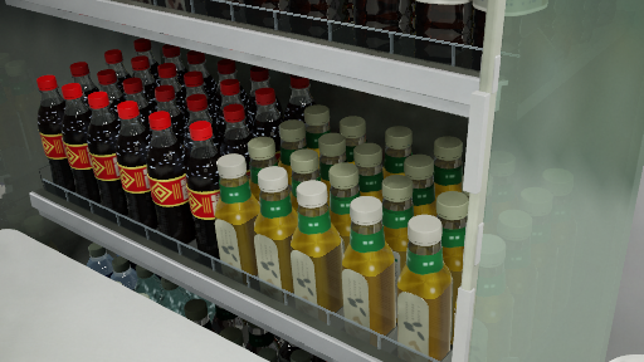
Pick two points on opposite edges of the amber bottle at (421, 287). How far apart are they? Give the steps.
Physical size ≈ 6.2 cm
Edge pixels: (397, 287), (451, 287)
Apparent size = 451 − 397 = 54 px
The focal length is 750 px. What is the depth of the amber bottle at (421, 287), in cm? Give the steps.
Depth = focal length × physical size ÷ apparent size = 750 × 6.2 ÷ 54 = 86.1 cm
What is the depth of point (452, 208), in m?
0.87
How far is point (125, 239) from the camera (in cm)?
117.2
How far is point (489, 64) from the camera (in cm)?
57.8
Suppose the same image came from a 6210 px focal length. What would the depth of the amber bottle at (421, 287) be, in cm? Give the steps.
Depth = focal length × physical size ÷ apparent size = 6210 × 6.2 ÷ 54 = 713.0 cm
